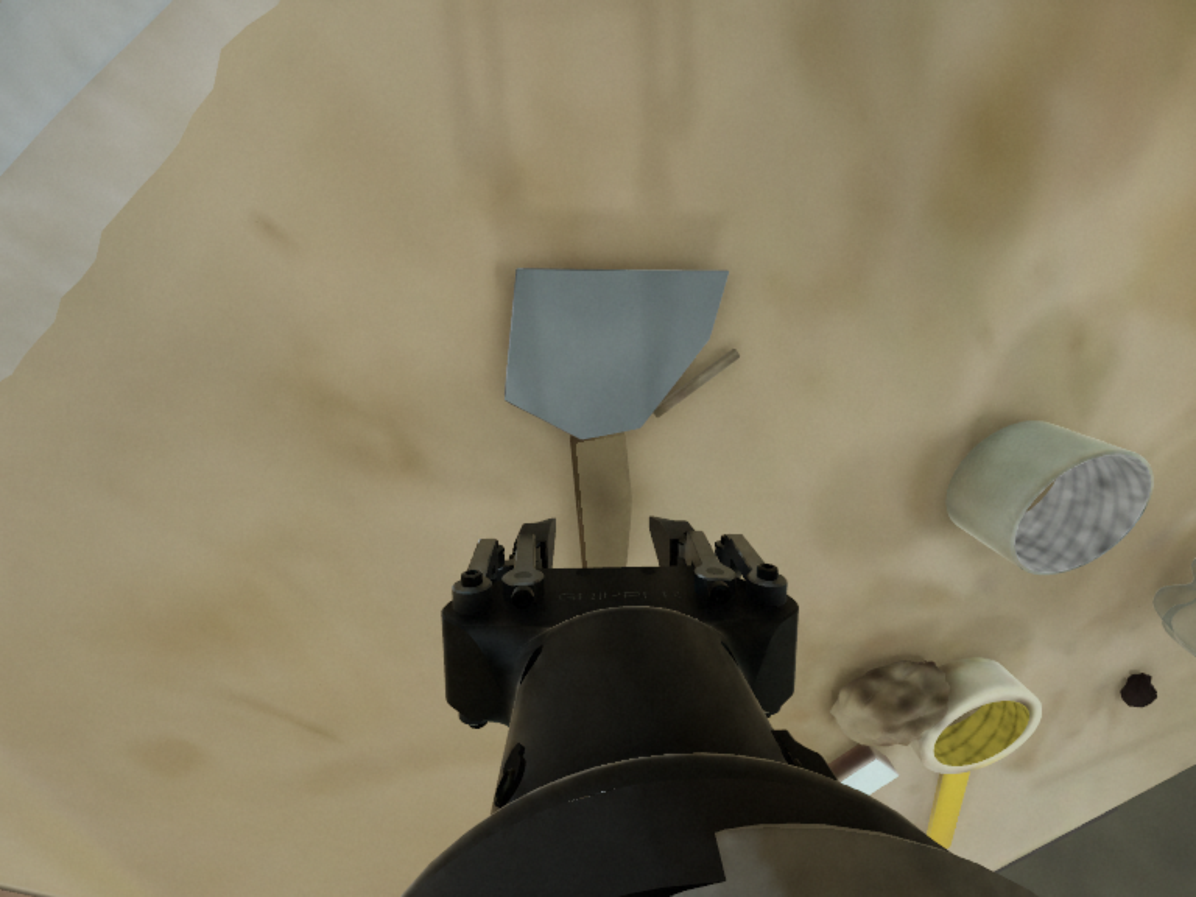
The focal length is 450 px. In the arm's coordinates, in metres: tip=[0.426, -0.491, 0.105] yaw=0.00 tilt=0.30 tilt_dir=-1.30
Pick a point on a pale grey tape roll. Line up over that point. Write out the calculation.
Pale grey tape roll: pixel (1048, 533)
Where the gripper would land: (599, 508)
Offset right in the image ≈ 0.287 m
Offset up in the image ≈ -0.037 m
Image right, in the arm's axes = (cos(yaw), sin(yaw)) = (cos(0.00), sin(0.00)) = (1.000, 0.000)
Image up, in the arm's axes = (-sin(yaw), cos(yaw)) = (0.000, 1.000)
Move = offset right × image right + offset up × image up = 0.287 × (1.000, 0.000) + (-0.037) × (0.000, 1.000) = (0.287, -0.037) m
New position = tip + move = (0.426, -0.491) + (0.287, -0.037) = (0.713, -0.528) m
Distance to move = √(0.287² + (-0.037)²) = 0.289 m
Already lined up (within 0.02 m)? 0.289 ≥ 0.02, so no
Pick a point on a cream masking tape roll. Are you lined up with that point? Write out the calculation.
Cream masking tape roll: pixel (1016, 717)
Where the gripper would land: (599, 508)
Offset right in the image ≈ 0.338 m
Offset up in the image ≈ -0.218 m
Image right, in the arm's axes = (cos(yaw), sin(yaw)) = (cos(0.00), sin(0.00)) = (1.000, 0.000)
Image up, in the arm's axes = (-sin(yaw), cos(yaw)) = (0.000, 1.000)
Move = offset right × image right + offset up × image up = 0.338 × (1.000, 0.000) + (-0.218) × (0.000, 1.000) = (0.338, -0.218) m
New position = tip + move = (0.426, -0.491) + (0.338, -0.218) = (0.764, -0.709) m
Distance to move = √(0.338² + (-0.218)²) = 0.402 m
Lined up (within 0.02 m)? 0.402 ≥ 0.02, so no
